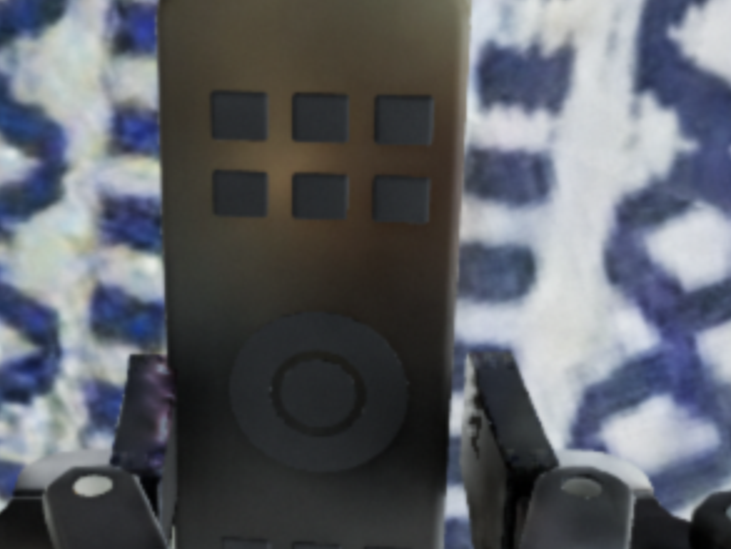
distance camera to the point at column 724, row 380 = 28.7 cm
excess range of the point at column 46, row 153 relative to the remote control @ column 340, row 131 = 9.2 cm
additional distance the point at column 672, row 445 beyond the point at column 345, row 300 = 9.7 cm
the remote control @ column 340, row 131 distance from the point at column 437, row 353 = 3.5 cm
